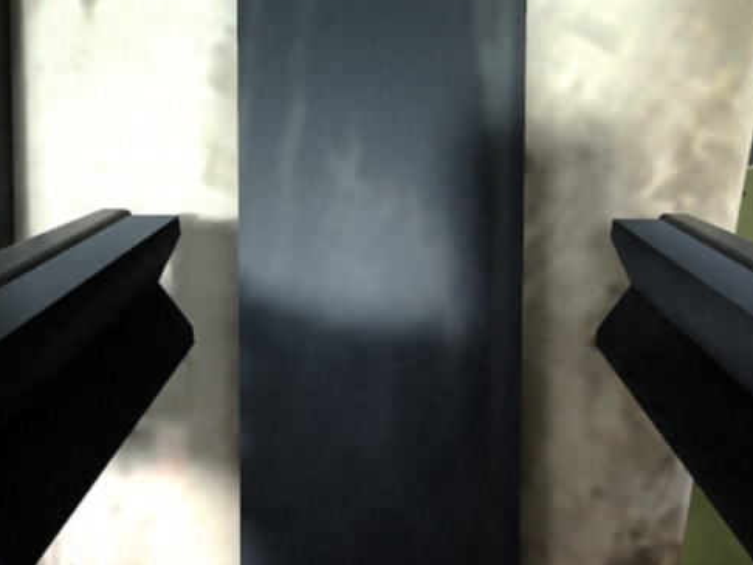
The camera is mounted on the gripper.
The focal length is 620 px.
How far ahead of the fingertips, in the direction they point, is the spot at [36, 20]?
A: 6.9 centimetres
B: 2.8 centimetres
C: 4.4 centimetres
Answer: B
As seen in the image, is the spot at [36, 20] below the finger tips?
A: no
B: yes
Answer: A
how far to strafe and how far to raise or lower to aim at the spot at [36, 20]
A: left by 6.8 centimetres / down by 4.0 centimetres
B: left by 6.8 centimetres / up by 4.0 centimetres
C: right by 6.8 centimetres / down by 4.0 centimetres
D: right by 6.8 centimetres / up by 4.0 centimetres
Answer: B
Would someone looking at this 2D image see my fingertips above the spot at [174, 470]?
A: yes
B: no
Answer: A
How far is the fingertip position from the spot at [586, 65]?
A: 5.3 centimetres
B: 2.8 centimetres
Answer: A
